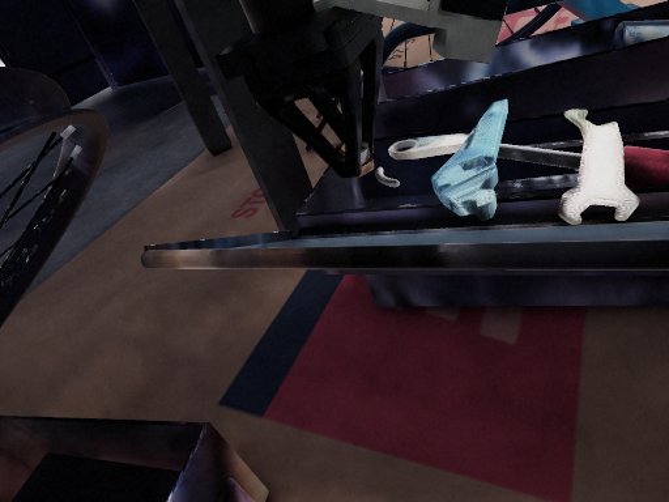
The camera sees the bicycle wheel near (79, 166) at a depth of 33 centimetres.
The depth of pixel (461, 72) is 44 centimetres.
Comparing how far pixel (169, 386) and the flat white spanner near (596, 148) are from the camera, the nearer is the flat white spanner near (596, 148).
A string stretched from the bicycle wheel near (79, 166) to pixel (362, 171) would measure 21 centimetres.
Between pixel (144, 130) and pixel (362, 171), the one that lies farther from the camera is pixel (144, 130).
